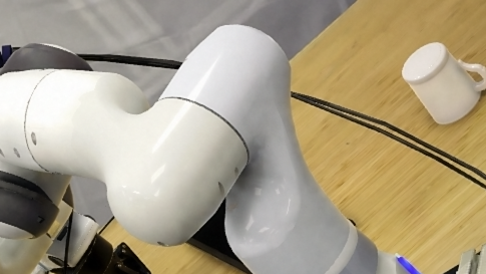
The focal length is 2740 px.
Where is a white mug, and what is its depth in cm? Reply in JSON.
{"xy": [428, 76], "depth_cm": 347.2}
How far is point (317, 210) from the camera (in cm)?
278.0
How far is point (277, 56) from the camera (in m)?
2.759
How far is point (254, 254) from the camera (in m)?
2.784
